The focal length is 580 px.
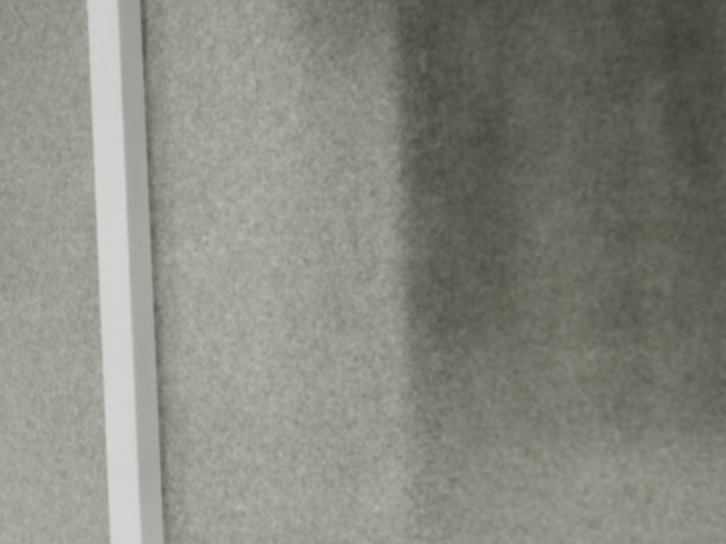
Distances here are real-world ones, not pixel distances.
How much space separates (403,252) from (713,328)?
38.6 cm

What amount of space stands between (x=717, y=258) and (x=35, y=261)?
3.427 feet

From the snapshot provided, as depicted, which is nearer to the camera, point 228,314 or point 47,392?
point 228,314

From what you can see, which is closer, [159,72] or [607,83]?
[607,83]

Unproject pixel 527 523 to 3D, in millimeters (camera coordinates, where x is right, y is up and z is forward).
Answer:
(214, -329, 769)

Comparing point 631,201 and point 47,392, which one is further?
point 47,392

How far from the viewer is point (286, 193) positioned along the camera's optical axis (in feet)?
2.82

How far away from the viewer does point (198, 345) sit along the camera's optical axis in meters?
0.91

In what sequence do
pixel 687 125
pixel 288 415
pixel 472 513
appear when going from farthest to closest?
pixel 288 415 → pixel 472 513 → pixel 687 125

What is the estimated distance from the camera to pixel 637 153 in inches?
28.38

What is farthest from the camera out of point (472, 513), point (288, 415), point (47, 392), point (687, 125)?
point (47, 392)

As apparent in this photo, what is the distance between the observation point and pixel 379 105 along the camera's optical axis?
2.671 feet

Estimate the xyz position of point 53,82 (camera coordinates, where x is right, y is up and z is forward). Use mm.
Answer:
(-540, 330, 983)

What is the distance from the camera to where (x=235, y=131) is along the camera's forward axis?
88.1 cm

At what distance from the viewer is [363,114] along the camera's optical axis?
0.82 metres

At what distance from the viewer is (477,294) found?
78.1 centimetres

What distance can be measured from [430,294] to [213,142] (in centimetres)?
41.2

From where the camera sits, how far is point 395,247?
2.664 ft

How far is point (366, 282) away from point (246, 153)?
0.899 ft

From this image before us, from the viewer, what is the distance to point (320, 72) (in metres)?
0.84

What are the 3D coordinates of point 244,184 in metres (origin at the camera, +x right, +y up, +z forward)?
(-0.183, 0.135, 0.879)

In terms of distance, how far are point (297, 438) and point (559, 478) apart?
1.205 feet

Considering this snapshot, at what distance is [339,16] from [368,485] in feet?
2.22
